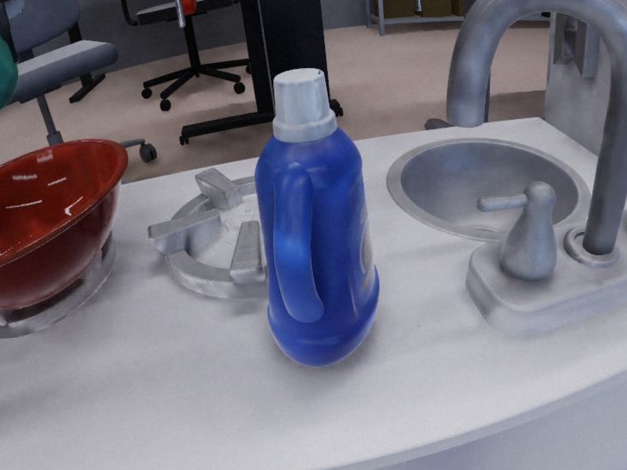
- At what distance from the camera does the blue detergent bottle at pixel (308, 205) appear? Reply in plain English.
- From where the picture was taken, the blue detergent bottle at pixel (308, 205) is about 16.3 cm away.
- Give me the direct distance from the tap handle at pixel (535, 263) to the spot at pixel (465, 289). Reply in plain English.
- Between the tap handle at pixel (535, 263) and the spot at pixel (465, 289), the distance is 4.7 cm.
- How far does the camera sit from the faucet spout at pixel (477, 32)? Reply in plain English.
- The depth of the faucet spout at pixel (477, 32) is 17.5 cm.
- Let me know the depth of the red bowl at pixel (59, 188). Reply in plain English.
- The camera is separated from the red bowl at pixel (59, 188) by 29.6 cm.
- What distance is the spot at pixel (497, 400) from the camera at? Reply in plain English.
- As far as I can tell, the spot at pixel (497, 400) is 18.0 cm from the camera.
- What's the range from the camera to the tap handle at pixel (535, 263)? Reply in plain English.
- The camera sees the tap handle at pixel (535, 263) at a depth of 20.4 cm.
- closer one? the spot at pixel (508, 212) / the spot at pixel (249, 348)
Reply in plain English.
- Of the spot at pixel (508, 212) and the spot at pixel (249, 348), the camera is closer to the spot at pixel (249, 348).
